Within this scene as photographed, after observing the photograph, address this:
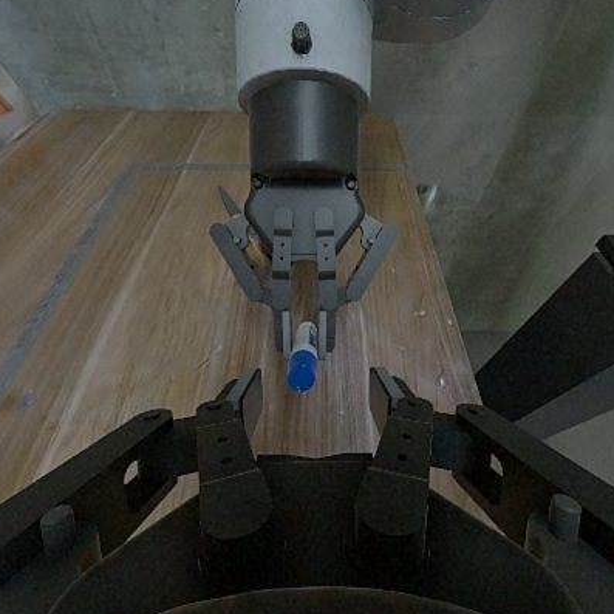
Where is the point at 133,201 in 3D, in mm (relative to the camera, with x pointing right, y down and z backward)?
(-265, -163, -502)

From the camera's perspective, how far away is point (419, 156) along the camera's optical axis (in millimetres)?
750

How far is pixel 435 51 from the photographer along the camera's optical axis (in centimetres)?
59.2

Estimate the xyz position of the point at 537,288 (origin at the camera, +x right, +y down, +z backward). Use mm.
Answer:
(856, -67, -1104)

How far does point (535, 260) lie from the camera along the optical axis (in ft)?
3.27

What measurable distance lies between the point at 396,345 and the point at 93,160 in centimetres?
61.5

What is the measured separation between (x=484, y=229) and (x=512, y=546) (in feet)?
3.38

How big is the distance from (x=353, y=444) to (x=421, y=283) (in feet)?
0.70

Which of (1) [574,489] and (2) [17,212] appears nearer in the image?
(1) [574,489]

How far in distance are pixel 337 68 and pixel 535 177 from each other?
0.86 meters

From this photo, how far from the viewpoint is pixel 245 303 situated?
375 mm

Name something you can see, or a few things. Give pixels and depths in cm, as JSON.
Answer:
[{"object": "blue pen cap", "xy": [303, 379], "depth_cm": 17.6}]

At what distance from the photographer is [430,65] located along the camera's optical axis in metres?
0.61

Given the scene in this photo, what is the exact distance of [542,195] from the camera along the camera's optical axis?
2.673ft

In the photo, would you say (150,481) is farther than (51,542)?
Yes

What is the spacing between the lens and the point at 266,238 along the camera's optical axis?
21.6 centimetres

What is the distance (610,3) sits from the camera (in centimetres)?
52.5

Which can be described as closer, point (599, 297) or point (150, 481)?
point (150, 481)
